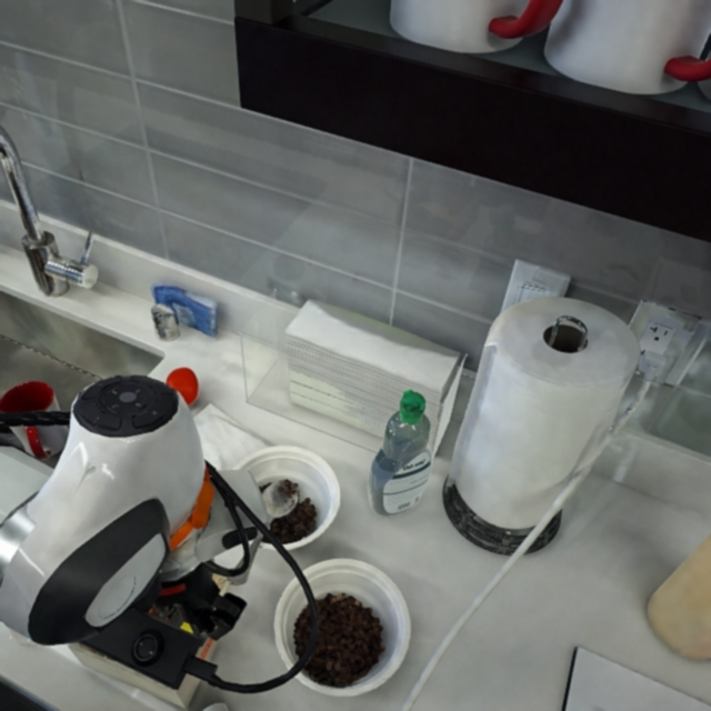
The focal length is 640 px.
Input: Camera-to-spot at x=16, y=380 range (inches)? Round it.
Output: 49
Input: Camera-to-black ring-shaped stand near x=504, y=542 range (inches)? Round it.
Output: 33
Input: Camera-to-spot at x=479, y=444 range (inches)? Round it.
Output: 30
